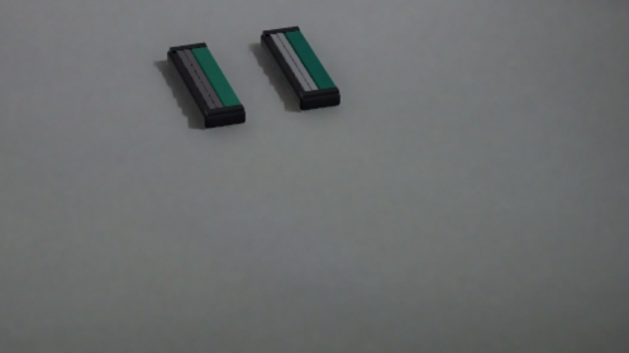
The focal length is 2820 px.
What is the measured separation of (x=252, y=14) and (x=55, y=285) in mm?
144

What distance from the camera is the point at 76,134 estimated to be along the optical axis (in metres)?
0.721

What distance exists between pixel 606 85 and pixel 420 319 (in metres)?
0.123

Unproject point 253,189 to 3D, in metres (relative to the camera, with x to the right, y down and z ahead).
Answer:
(-0.015, 0.003, 0.698)

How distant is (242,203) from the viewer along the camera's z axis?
693 mm

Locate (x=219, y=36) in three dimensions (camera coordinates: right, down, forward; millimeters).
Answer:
(-26, -38, 768)

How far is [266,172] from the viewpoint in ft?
2.314

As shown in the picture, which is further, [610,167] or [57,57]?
[57,57]

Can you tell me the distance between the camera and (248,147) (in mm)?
716

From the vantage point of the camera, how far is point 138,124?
2.382 ft

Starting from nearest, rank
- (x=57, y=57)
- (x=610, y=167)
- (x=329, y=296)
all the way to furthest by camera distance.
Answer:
(x=329, y=296)
(x=610, y=167)
(x=57, y=57)

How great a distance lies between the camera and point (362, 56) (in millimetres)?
758

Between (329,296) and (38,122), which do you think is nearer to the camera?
(329,296)

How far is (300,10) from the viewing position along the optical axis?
78.1 centimetres

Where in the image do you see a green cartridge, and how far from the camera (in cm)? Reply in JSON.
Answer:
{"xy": [214, 85], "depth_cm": 73.4}

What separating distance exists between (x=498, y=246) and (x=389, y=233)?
0.027 m

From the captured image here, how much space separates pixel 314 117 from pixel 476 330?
0.106 metres

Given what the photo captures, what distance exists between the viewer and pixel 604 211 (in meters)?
0.689
